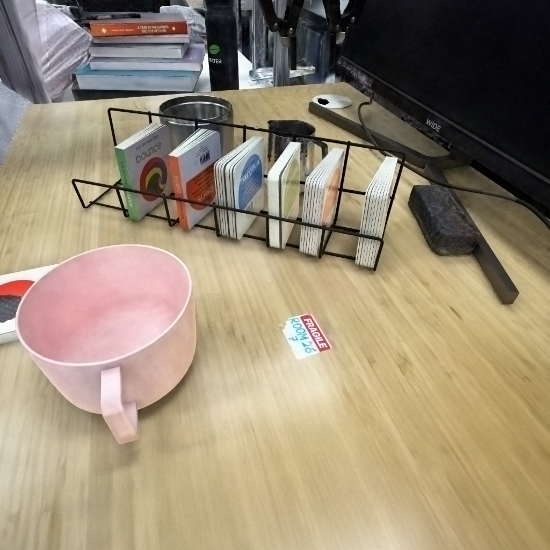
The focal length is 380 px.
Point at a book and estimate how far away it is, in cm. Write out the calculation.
Position in the image: (134, 77)
Endpoints: (76, 77), (199, 77)
Span in the image = 199 − 76 = 123 px
True span ≈ 29.4 cm
Distance from the camera = focal length × true span ÷ span in the image = 380 × 29.4 ÷ 123 = 90.8 cm
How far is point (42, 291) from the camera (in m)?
0.30
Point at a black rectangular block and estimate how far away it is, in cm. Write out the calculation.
Position in the image: (447, 230)
Endpoints: (422, 234), (460, 207)
Span in the image = √((460 − 422)² + (234 − 207)²) = 47 px
True span ≈ 6.0 cm
Distance from the camera = focal length × true span ÷ span in the image = 380 × 6.0 ÷ 47 = 48.5 cm
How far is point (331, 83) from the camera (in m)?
0.99
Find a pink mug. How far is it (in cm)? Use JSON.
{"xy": [107, 311], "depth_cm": 36.6}
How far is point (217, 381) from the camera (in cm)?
33.4
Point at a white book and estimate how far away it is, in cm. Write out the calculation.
Position in the image: (279, 196)
Endpoints: (282, 217), (284, 149)
Span in the image = √((284 − 282)² + (217 − 149)²) = 68 px
True span ≈ 8.1 cm
Distance from the camera = focal length × true span ÷ span in the image = 380 × 8.1 ÷ 68 = 45.3 cm
